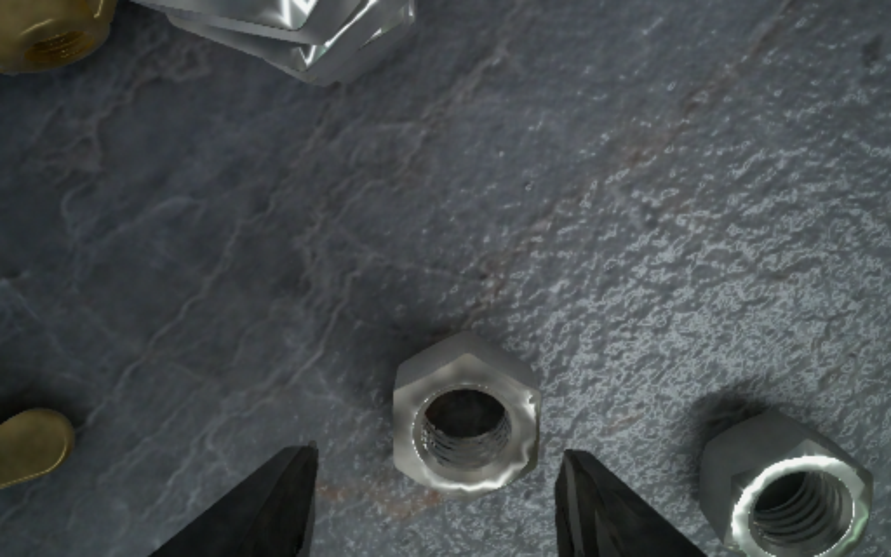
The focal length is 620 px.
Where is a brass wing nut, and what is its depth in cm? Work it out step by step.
Pixel: (47, 449)
Edges: (37, 409), (37, 476)
Span in the image = 476 - 409 = 67 px
Real span ≈ 1.2 cm
Depth = focal length * real span / span in the image = 620 * 1.2 / 67 = 11.1 cm
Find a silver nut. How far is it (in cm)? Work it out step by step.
Pixel: (428, 380)
Edges: (467, 330), (467, 503)
Span in the image = 503 - 330 = 173 px
Real span ≈ 2.8 cm
Depth = focal length * real span / span in the image = 620 * 2.8 / 173 = 10.0 cm
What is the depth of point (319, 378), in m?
0.11
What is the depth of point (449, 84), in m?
0.10
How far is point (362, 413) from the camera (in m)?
0.11
